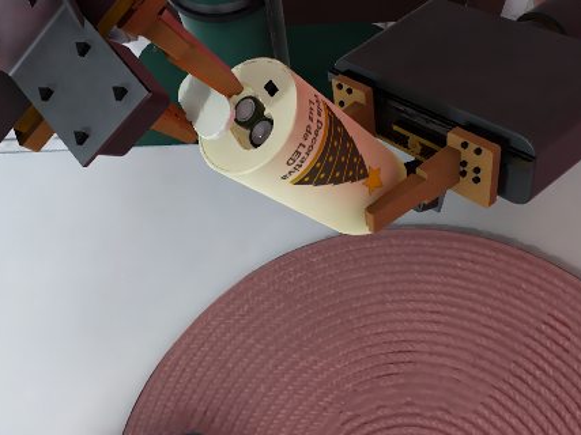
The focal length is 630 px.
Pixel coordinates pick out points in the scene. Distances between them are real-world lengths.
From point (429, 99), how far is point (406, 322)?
0.496ft

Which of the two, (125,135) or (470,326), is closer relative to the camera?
(125,135)

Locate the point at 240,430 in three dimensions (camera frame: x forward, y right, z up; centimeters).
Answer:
(39.5, -3.2, -13.4)

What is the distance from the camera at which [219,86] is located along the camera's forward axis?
23.4 centimetres

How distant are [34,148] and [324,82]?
1004mm

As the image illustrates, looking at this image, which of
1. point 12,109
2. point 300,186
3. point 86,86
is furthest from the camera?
point 300,186

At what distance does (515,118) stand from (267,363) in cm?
21.4

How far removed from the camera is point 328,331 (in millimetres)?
414

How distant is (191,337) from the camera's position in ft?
1.374

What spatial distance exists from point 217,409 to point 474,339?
0.170 meters

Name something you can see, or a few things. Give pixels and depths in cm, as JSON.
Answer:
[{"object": "white battery cover", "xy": [200, 103], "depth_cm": 24.4}, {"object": "unlit cream candle", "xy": [336, 184], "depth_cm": 28.2}]

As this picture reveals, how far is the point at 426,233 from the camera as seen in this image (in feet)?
1.421

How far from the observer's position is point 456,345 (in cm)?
40.4

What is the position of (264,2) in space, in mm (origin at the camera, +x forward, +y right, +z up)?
(717, -30, 246)

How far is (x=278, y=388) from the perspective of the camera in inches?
15.84

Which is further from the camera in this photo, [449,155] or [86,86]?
[449,155]

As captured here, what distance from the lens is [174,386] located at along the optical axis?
1.337 ft

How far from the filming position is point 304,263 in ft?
1.417
